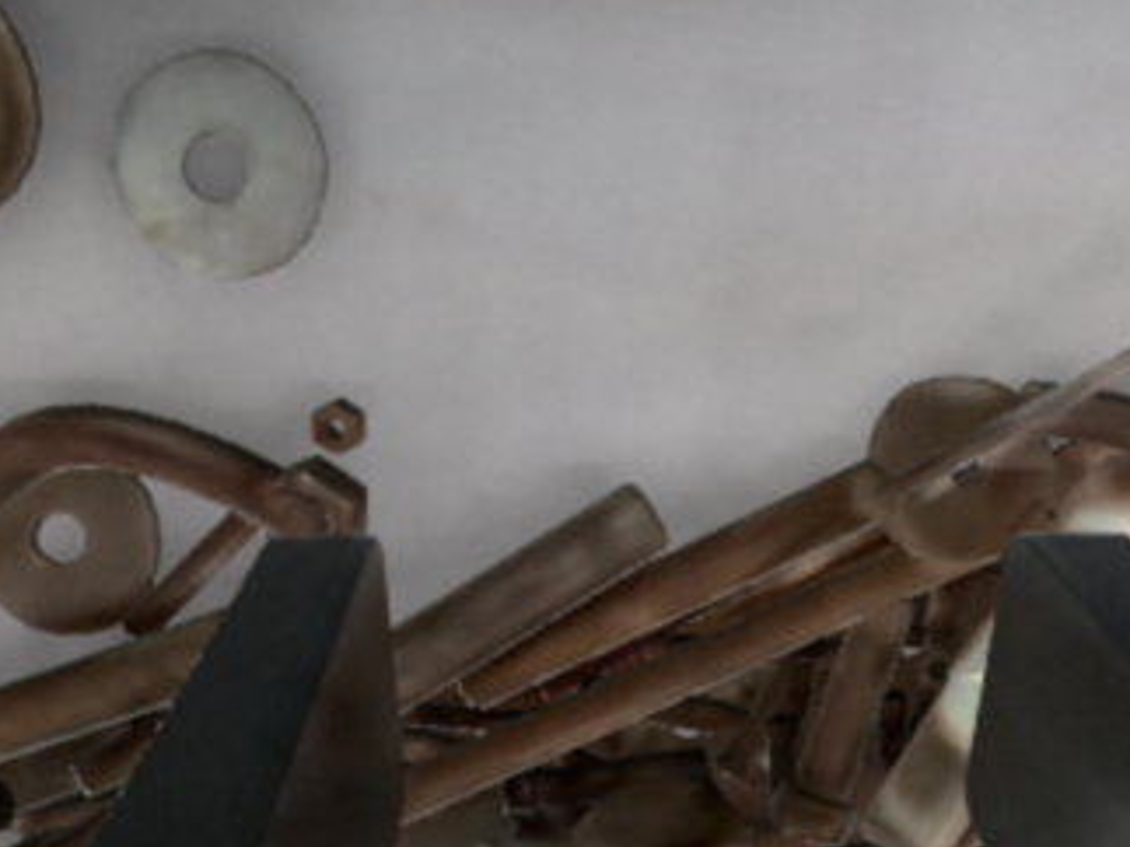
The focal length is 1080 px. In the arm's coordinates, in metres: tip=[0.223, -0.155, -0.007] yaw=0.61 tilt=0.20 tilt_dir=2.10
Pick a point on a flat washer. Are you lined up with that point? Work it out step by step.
Flat washer: at (274, 117)
Going straight down, the gripper lands at: (620, 442)
Error right in the image ≈ -0.044 m
Error up in the image ≈ 0.042 m
Image right, in the arm's axes = (cos(yaw), sin(yaw)) = (cos(0.61), sin(0.61)) = (0.820, 0.573)
Image up, in the arm's axes = (-sin(yaw), cos(yaw)) = (-0.573, 0.820)
Move = error right × image right + error up × image up = -0.044 × (0.820, 0.573) + 0.042 × (-0.573, 0.820) = (-0.060, 0.009) m
Target = tip + move = (0.223, -0.155) + (-0.060, 0.009) = (0.163, -0.146) m
Distance to move = √((-0.060)² + 0.009²) = 0.061 m
Lined up (within 0.02 m)? 0.061 ≥ 0.02, so no
